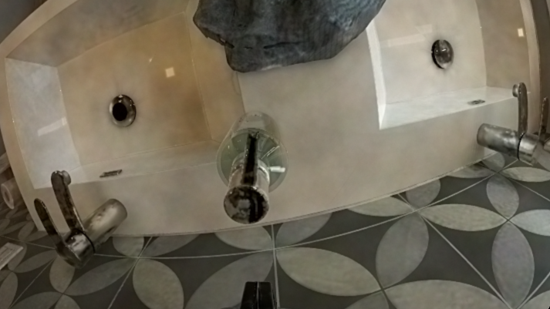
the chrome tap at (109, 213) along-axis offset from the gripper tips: 19.6 cm
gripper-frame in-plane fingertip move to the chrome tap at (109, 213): 25.4 cm left, 1.3 cm down
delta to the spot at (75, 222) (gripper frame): 26.8 cm left, 1.7 cm down, 12.5 cm forward
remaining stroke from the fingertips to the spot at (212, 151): 25.6 cm
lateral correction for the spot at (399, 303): right
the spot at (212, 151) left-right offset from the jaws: 8.4 cm left
